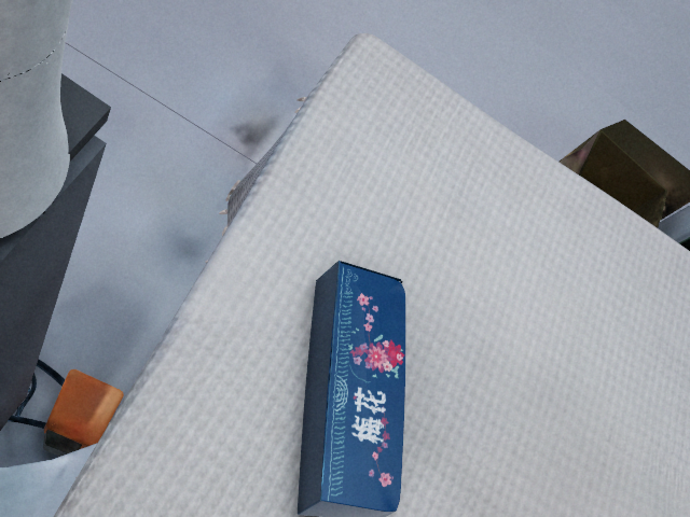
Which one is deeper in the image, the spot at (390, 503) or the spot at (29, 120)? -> spot at (390, 503)
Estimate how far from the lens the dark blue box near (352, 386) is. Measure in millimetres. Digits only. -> 492
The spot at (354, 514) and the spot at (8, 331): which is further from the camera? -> spot at (8, 331)
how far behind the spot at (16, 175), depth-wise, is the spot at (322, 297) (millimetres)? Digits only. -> 105
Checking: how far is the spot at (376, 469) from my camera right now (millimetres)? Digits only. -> 474
